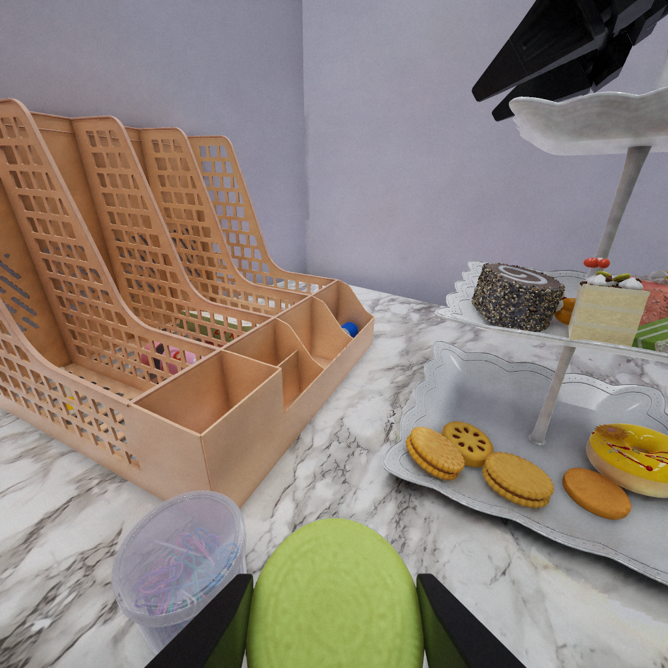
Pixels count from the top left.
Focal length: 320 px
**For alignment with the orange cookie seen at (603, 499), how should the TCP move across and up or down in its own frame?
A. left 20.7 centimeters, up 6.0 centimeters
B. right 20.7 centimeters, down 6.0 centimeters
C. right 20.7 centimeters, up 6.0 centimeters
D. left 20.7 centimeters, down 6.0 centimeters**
B.

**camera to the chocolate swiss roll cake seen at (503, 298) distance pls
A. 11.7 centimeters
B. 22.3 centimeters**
B.

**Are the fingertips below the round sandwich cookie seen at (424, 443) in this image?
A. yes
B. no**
A.

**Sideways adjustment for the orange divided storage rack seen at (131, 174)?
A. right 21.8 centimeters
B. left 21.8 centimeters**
B.

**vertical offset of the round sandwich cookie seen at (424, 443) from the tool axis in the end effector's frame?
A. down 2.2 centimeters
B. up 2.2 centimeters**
A.

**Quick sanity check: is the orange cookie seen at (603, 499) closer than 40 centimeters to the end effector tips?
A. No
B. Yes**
B.

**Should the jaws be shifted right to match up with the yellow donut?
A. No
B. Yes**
B.

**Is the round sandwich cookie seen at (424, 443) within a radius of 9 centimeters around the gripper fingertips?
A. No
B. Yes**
A.

